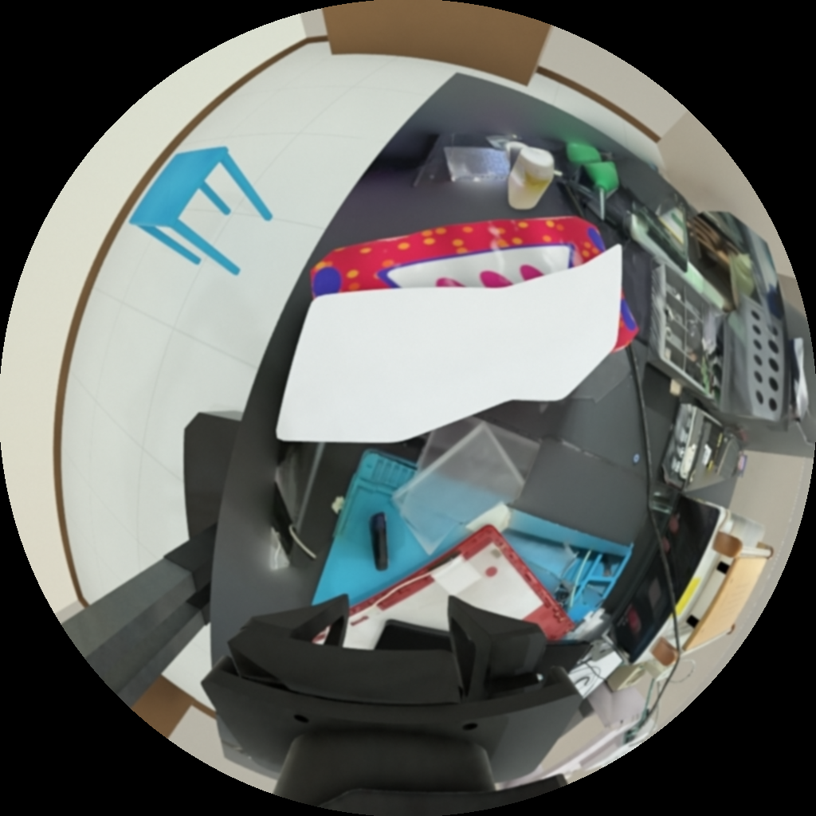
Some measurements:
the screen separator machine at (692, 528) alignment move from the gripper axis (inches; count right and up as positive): [11.9, -0.4]
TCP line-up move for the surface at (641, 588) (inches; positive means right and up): [10.7, -3.5]
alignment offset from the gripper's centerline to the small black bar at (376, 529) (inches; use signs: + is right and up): [-0.7, 1.0]
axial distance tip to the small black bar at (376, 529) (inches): 2.6
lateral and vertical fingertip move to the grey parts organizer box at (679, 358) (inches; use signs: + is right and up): [10.8, 6.5]
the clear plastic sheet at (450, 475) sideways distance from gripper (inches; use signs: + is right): 1.5
